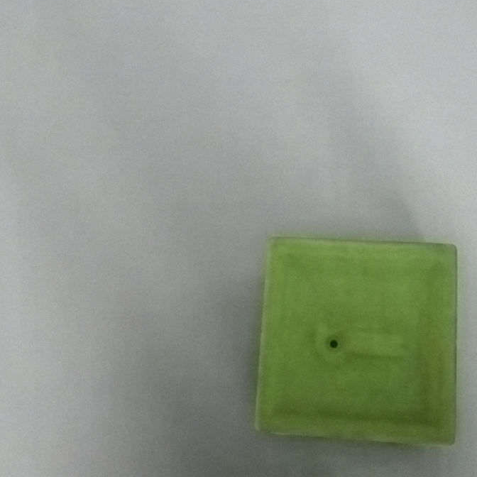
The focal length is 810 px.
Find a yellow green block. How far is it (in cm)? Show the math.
Position in the image: (397, 319)
Edges: (354, 438), (364, 240)
Apparent span = √((364 - 354)² + (438 - 240)²) = 198 px
Real span ≈ 5.4 cm
Depth = focal length · real span / apparent span = 810 · 5.4 / 198 = 22.1 cm
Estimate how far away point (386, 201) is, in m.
0.29
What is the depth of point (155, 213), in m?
0.30
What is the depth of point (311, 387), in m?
0.22
